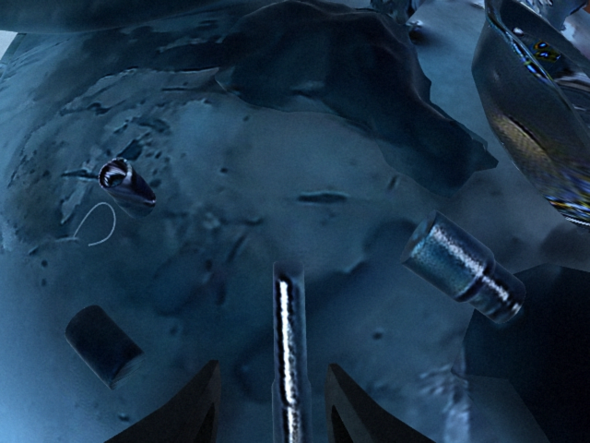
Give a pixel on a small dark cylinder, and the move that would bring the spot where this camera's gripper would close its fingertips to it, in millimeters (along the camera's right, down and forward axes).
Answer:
(121,355), offset (-62, 0, 2)

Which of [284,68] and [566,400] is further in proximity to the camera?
[284,68]

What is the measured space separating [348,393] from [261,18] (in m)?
0.215

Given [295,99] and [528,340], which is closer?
[528,340]

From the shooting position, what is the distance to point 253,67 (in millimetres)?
160

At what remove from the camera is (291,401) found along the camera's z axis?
0.344 ft

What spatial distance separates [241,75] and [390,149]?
9.4cm

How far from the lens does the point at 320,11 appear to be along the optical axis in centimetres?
17.8

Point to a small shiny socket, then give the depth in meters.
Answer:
[110,178], 0.121 meters

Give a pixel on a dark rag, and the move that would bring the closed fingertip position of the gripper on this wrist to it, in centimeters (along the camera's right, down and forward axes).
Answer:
[299, 65], offset (1.0, -14.2, 5.9)

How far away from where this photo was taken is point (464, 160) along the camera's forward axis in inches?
5.94

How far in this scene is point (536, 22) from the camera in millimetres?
165

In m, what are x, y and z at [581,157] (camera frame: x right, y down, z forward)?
(0.154, -0.034, 0.110)

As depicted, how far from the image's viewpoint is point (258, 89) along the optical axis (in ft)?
0.522

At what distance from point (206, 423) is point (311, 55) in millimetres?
182

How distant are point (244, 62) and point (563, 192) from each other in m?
0.209

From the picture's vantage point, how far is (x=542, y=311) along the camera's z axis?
9.1cm

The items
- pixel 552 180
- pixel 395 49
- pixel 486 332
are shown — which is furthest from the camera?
pixel 395 49

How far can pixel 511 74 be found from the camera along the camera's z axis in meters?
0.134

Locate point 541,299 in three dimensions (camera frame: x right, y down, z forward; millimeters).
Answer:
(101, 32, 94)
